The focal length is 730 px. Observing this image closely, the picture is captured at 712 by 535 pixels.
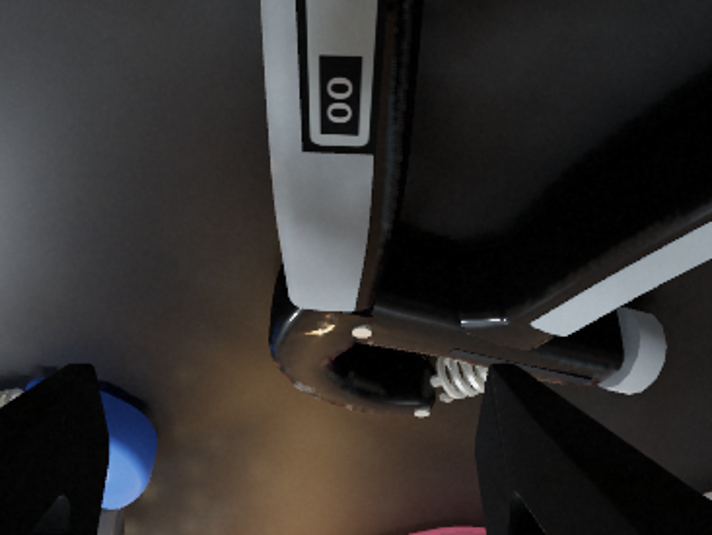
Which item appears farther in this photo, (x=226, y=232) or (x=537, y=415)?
(x=226, y=232)

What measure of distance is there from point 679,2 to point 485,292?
0.217 feet

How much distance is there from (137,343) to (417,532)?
0.193m

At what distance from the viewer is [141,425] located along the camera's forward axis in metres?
0.246

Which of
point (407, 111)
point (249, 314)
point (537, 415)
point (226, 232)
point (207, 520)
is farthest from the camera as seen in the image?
point (207, 520)

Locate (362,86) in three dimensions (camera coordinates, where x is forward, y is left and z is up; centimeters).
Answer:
(9.8, -0.1, 2.4)

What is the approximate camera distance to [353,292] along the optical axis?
0.474 feet

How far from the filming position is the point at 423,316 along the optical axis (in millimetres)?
157

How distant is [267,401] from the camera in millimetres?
243

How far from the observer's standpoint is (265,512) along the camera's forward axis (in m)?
0.338

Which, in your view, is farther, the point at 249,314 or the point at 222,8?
the point at 249,314

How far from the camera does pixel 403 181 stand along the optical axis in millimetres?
120

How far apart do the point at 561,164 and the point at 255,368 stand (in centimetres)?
11.7

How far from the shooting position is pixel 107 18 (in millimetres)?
125

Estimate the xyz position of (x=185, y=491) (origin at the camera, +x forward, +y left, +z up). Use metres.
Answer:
(0.321, 0.077, -0.101)

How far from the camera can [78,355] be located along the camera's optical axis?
224 millimetres

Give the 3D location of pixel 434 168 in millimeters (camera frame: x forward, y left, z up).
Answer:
(152, -16, 20)

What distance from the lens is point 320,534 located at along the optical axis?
1.182 feet

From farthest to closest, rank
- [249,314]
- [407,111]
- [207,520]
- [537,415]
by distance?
[207,520], [249,314], [407,111], [537,415]

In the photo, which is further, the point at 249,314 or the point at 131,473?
the point at 131,473

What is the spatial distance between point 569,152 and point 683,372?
99 millimetres

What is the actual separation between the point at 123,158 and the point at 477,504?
8.91 inches

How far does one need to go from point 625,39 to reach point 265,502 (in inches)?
10.35
